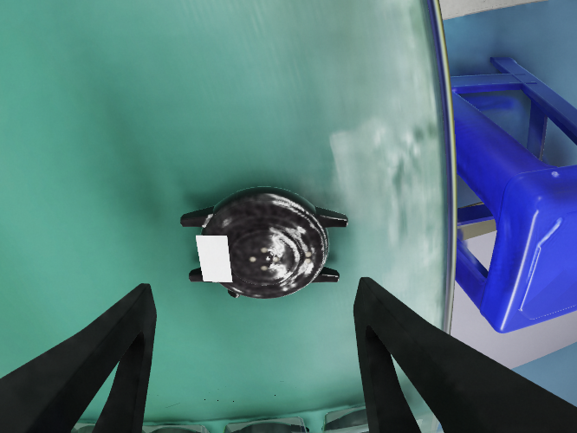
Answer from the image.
If I'm looking through this camera, how far away is the blue plastic stool at pixel column 568, row 235?
[A] 0.212 m
[B] 0.398 m
[C] 0.749 m
[D] 0.113 m
Answer: B
Which of the stack tray at pixel column 261, row 430 or the spot at column 39, row 46 is the shorter distance from the camera?
[A] the spot at column 39, row 46
[B] the stack tray at pixel column 261, row 430
Answer: A
I want to know how far the spot at column 344, row 145 is from the camera.
[A] 0.119 m
[B] 0.239 m
[C] 0.059 m
Answer: A
Which is closer to where the photo was taken from, the spot at column 573, row 290 or the spot at column 262, row 22?
[A] the spot at column 573, row 290
[B] the spot at column 262, row 22
Answer: B
How long would a straight line from the stack tray at pixel column 261, row 430 to the blue plastic stool at pixel column 568, row 235 be?
[A] 0.276 m
[B] 0.439 m
Answer: B
what depth is the spot at column 252, row 163 at
[A] 0.013 m
[B] 0.120 m
[C] 0.057 m
[D] 0.027 m
Answer: B
distance camera the spot at column 95, row 75
[A] 0.562 m
[B] 0.178 m
[C] 0.100 m
[D] 0.316 m
Answer: C
